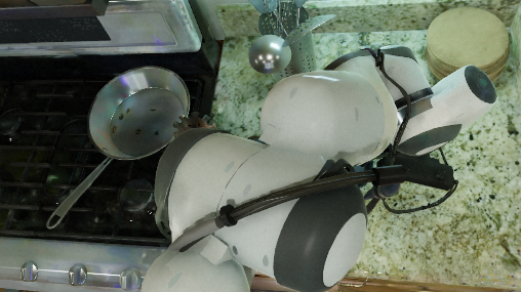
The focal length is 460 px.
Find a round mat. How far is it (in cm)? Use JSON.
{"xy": [453, 37], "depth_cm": 105.7}
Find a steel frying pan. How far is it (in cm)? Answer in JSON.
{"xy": [125, 116], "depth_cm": 119.4}
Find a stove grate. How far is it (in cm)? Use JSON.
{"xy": [120, 212], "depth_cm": 108.2}
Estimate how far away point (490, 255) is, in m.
0.924
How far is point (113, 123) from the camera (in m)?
1.191
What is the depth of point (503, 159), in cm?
100.4
